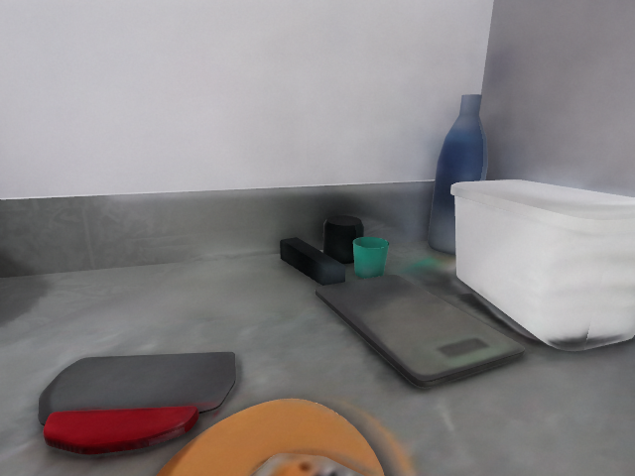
Query: Along the viewing direction, how far away is the white lidded tub @ (554,278)? Report lengths in mm.
Result: 392 millimetres
Query: Please tell me the depth of the green cup @ (376,253) as seen from the camera. Report lengths in mm.
Result: 554 millimetres
Query: Estimate the distance between the camera and the dough cutter @ (84,424). Report lengths in mm.
Result: 291 millimetres
